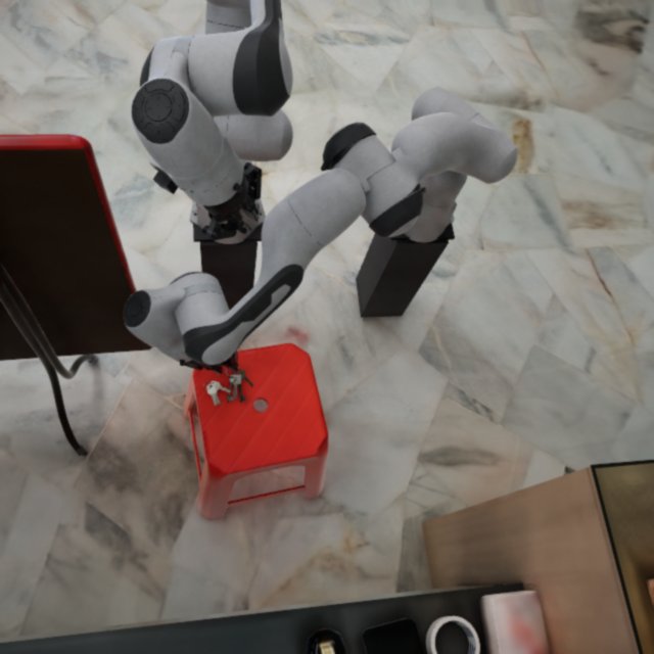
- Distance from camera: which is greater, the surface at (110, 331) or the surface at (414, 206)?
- the surface at (110, 331)
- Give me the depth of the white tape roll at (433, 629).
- 1.14 meters
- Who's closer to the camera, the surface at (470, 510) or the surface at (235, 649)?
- the surface at (235, 649)
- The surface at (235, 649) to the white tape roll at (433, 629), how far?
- 0.36 meters
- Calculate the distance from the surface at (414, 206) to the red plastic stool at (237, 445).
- 0.65 meters
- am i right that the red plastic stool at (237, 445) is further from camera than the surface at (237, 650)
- yep
